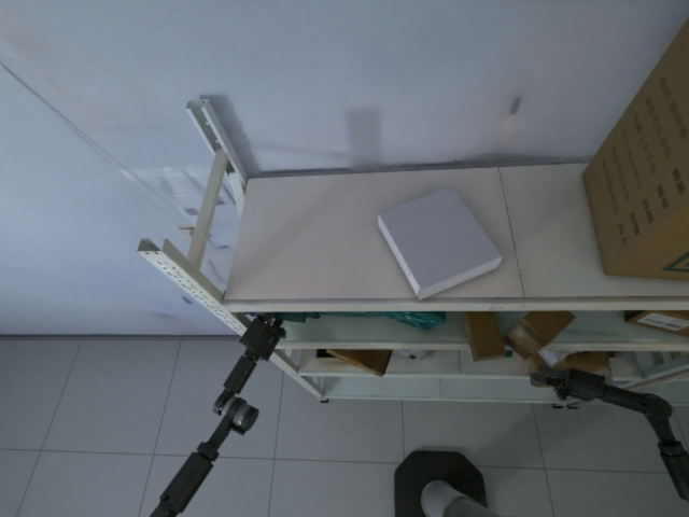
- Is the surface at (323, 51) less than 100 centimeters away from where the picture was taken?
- Yes.
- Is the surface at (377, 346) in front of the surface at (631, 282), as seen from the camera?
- No.
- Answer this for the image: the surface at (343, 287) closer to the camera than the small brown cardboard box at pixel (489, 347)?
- Yes.
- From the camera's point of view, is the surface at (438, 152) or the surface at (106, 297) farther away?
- The more distant is the surface at (106, 297).
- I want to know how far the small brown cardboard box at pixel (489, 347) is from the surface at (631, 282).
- Around 39.1 centimeters.
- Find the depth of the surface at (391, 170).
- It's roughly 103.2 centimeters from the lens.
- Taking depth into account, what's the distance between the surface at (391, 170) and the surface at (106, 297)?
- Around 185.3 centimeters.
